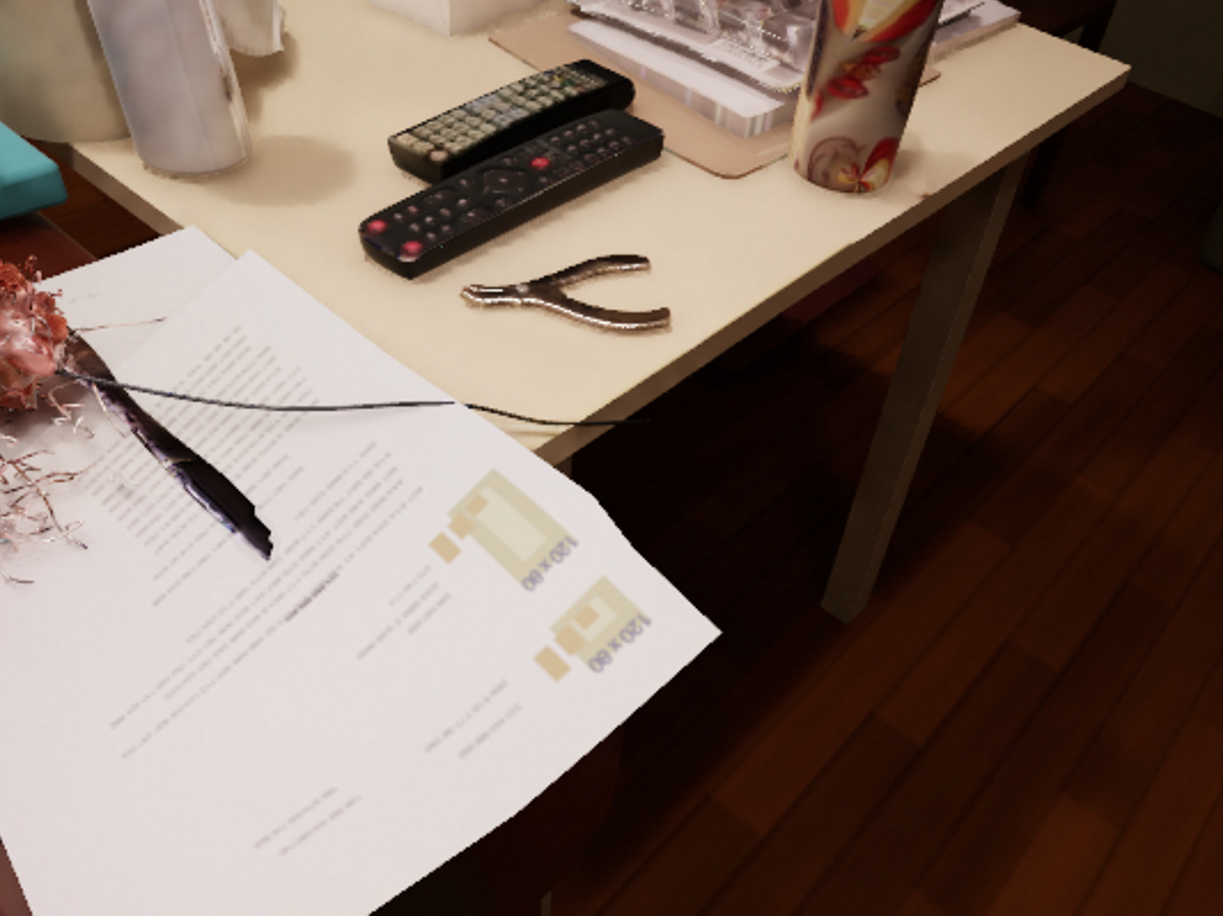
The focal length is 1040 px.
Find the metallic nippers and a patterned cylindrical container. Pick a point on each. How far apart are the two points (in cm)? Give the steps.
Metallic nippers: pixel (540, 290), depth: about 53.7 cm
Patterned cylindrical container: pixel (840, 125), depth: about 63.1 cm
Gap across the image: about 20.2 cm
Depth gap = 63.1 - 53.7 = 9.4 cm
Distance = sqrt(gap across the image^2 + depth gap^2) = sqrt(20.2^2 + 9.4^2) = 22.3 cm
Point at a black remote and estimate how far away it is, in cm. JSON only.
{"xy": [503, 198], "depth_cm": 57.3}
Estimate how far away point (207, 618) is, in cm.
35.6
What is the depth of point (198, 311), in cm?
48.0
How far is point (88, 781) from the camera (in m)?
0.306
